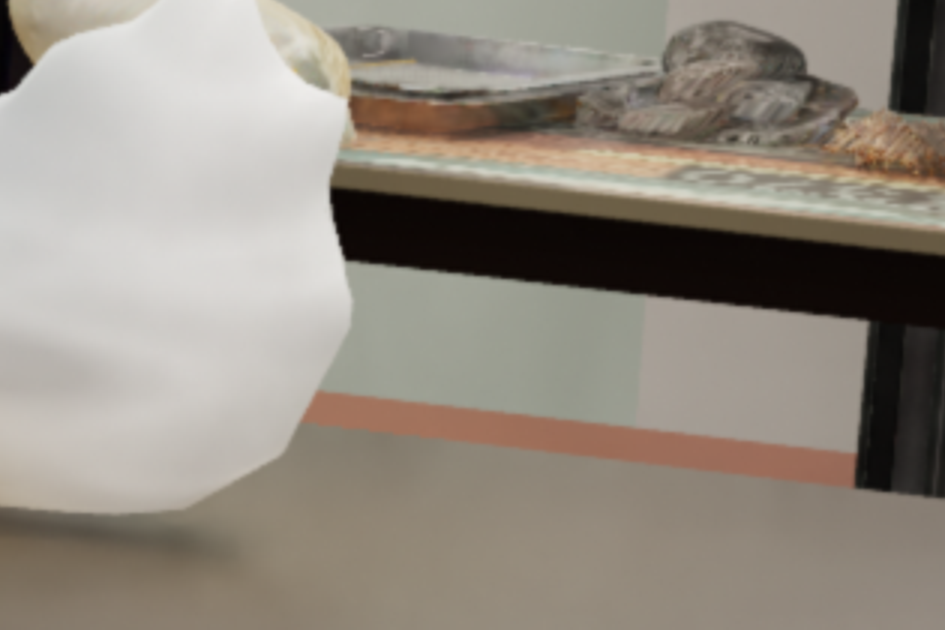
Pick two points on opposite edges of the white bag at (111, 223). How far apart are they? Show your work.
Real size ≈ 16.0 cm
Endpoints: (111, 27), (111, 513)
Size in pixels = 513 - 27 = 486 px
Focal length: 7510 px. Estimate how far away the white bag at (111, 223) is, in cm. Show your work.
Distance = focal length × real size / size in pixels = 7510 × 16.0 / 486 = 247.2 cm
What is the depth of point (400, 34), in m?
4.175
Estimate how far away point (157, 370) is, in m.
2.416
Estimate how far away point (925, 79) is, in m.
4.512
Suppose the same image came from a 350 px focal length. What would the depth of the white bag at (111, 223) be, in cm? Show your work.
Distance = focal length × real size / size in pixels = 350 × 16.0 / 486 = 11.5 cm
